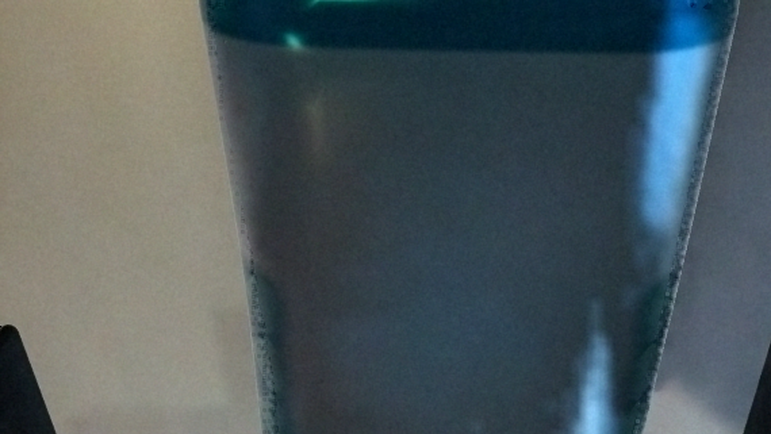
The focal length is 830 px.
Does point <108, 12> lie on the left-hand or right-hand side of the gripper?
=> left
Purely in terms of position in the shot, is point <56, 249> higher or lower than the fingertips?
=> higher
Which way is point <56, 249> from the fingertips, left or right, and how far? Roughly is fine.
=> 2 in left
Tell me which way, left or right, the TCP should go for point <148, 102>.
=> left
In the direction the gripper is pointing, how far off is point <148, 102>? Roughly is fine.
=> about 2 in
